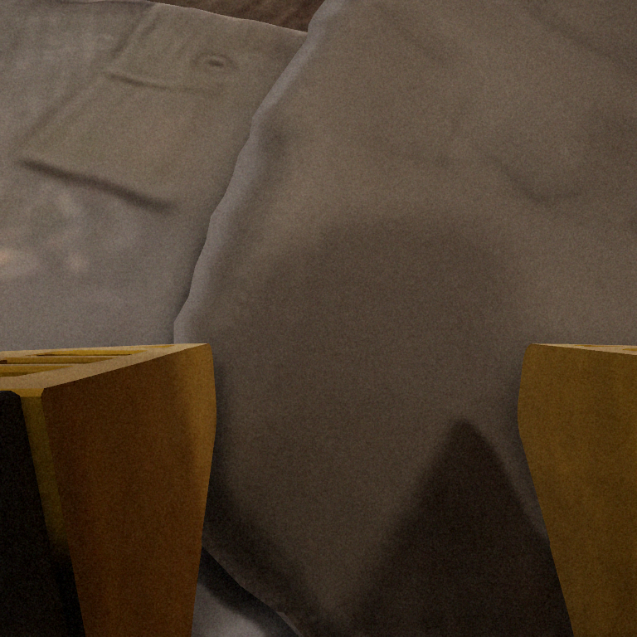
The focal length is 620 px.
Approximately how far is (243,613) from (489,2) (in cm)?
19.2

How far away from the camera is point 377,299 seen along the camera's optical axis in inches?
4.73

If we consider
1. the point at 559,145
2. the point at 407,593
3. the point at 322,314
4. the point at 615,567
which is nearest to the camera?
the point at 615,567

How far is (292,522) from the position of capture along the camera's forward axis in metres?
0.096

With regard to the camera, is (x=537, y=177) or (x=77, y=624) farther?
(x=537, y=177)

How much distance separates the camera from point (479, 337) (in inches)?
4.68

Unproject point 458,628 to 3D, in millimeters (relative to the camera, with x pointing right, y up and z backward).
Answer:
(21, -46, -91)

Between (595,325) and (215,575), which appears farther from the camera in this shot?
(595,325)

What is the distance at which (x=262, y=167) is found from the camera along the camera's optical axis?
0.144m

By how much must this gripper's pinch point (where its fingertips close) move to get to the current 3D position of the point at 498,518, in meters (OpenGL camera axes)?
(0.022, -0.025, -0.005)

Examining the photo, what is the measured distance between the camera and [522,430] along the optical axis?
0.098 meters

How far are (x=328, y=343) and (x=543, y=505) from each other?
0.044 m

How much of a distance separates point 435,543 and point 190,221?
0.091 meters

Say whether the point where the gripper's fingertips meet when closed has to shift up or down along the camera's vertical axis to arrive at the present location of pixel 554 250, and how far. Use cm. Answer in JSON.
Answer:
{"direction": "up", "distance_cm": 2.4}

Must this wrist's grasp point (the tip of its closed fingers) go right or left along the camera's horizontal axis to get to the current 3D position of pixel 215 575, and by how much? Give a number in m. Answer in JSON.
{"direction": "left", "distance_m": 0.025}

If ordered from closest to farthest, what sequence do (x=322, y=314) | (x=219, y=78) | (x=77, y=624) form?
(x=77, y=624)
(x=322, y=314)
(x=219, y=78)

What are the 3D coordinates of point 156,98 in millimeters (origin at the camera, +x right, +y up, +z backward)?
(-47, 64, -179)

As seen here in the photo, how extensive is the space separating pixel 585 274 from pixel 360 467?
68 mm

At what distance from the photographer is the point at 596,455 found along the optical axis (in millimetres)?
70

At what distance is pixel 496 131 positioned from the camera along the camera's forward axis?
166 millimetres

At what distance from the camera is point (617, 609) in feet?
0.211

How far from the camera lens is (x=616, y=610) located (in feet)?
0.212

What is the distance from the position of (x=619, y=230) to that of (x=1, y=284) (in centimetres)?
14.1

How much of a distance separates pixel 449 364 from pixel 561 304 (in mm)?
31

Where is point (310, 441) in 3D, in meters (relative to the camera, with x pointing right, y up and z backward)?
(-0.001, -0.020, -0.100)

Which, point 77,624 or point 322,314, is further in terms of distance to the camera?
point 322,314

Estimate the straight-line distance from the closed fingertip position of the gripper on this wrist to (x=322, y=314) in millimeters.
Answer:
21
